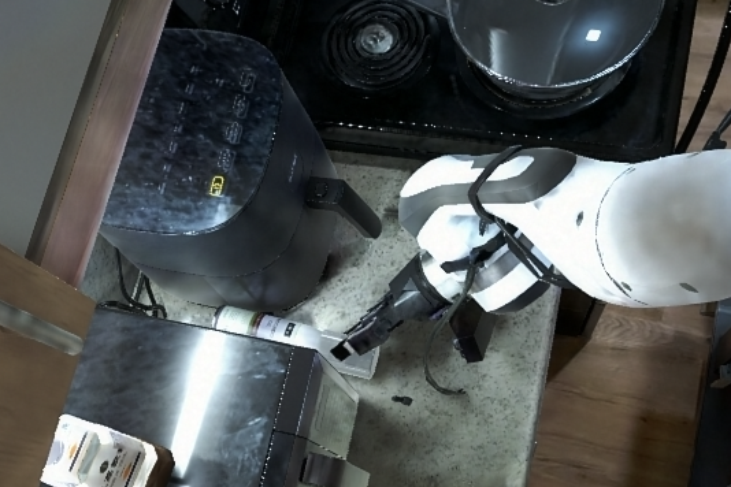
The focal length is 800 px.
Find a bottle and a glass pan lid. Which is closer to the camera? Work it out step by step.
Bottle: at (103, 457), depth ≈ 67.0 cm
Glass pan lid: at (497, 18), depth ≈ 102.4 cm
Depths: 67.0 < 102.4
Closer to the camera: bottle
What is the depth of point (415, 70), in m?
1.143
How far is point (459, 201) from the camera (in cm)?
74.0
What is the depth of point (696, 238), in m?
0.506
